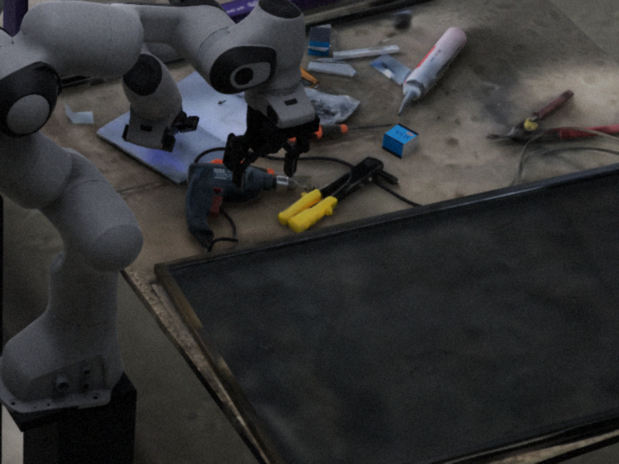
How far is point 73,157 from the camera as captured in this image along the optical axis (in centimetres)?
373.4

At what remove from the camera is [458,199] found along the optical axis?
4.425m

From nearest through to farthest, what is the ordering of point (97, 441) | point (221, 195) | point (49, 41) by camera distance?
point (49, 41) < point (97, 441) < point (221, 195)

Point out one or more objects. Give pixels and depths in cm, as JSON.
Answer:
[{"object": "small bent plate", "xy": [71, 114], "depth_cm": 456.1}, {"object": "blue grey power drill", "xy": [211, 187], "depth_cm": 435.0}, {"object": "white sealant cartridge", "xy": [415, 87], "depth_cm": 467.2}, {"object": "silvery plate offcut", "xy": [326, 67], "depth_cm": 476.5}, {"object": "yellow handled rivet gun", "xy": [292, 213], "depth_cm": 435.8}, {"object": "red handled pliers", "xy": [529, 126], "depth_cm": 463.7}]

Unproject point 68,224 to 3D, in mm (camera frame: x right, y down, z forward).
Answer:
(-371, -12, 3725)

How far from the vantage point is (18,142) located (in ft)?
11.743

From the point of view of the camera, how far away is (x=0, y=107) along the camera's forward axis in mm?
3454

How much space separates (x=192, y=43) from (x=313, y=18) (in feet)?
3.777

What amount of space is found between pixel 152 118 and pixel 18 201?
646 mm

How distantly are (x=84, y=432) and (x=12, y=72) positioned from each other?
0.757 m

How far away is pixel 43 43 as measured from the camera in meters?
3.505

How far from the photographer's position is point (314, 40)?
477.9 centimetres

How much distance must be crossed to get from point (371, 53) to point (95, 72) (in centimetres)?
131.5

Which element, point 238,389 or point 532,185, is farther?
point 532,185

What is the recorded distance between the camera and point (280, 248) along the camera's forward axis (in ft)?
14.051

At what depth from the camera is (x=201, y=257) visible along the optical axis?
422.9 centimetres

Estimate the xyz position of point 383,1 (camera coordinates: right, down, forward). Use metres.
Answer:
(0.151, -0.472, 4.951)

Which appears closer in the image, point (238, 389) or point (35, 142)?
point (35, 142)
